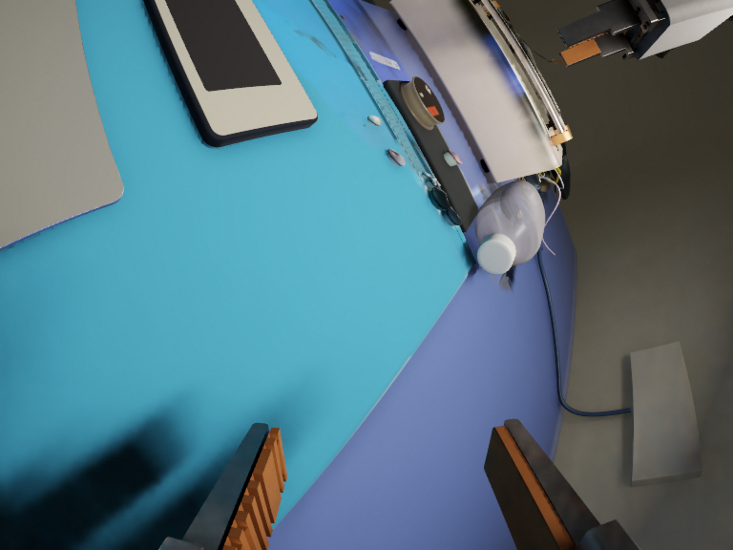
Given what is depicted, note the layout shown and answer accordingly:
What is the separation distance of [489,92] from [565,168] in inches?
14.12

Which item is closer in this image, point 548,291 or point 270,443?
point 270,443

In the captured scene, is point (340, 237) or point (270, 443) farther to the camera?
point (340, 237)

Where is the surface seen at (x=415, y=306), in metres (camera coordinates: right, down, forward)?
(0.030, 0.019, 0.204)

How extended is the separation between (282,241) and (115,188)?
74 millimetres

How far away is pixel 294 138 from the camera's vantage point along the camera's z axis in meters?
0.17

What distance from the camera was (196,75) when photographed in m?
0.12

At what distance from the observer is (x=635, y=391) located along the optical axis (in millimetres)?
356

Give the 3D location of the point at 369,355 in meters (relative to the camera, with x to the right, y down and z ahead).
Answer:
(0.002, 0.040, 0.167)

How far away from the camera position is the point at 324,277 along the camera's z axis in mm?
159

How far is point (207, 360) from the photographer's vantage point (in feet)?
0.36

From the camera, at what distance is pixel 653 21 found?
12.2 cm

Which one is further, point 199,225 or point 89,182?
point 199,225

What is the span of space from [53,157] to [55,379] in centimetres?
7.3

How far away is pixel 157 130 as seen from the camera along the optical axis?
11.2cm

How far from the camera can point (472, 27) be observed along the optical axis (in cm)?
29.9

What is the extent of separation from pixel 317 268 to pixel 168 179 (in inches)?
3.04
